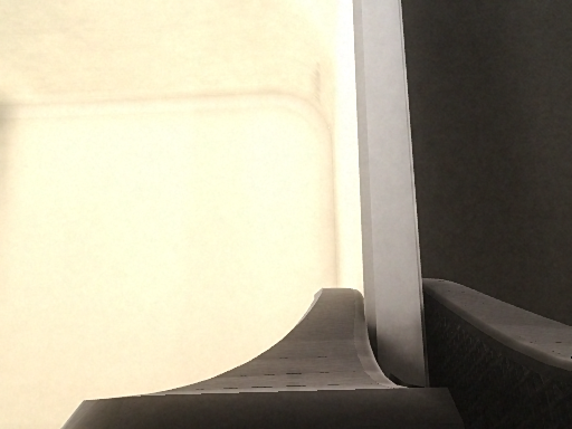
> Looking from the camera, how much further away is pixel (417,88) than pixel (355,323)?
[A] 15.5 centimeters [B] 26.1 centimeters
B
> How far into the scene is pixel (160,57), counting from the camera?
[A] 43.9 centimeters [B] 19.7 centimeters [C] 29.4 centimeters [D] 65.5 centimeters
C
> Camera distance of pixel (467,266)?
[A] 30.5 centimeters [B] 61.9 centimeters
A
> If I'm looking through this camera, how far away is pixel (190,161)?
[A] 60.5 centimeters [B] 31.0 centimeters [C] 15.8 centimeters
B
